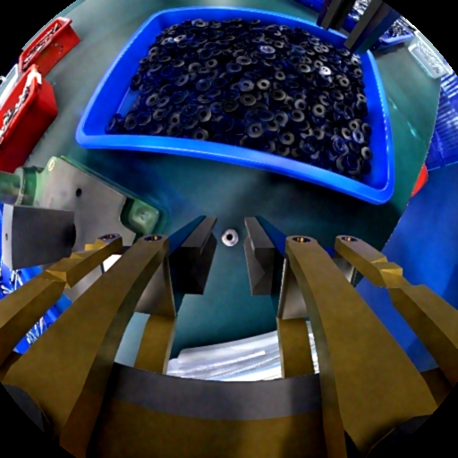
(1) sideways + vertical offset from gripper axis to the loose ring near (233, 233)
Solution: 0.2 cm to the right, then 0.8 cm down.
(2) Distance, please: fingertips to the spot at pixel (179, 74).
Solution: 16.7 cm.
(3) The loose ring near (233, 233): still ahead of the fingertips after they advance 1 cm in the direction they face? (yes/no)
Solution: Yes.
(4) What offset, measured in the gripper's frame, separates the fingertips from the spot at pixel (118, 162)?
Solution: 11.6 cm to the left, then 6.2 cm up, then 4.4 cm forward.
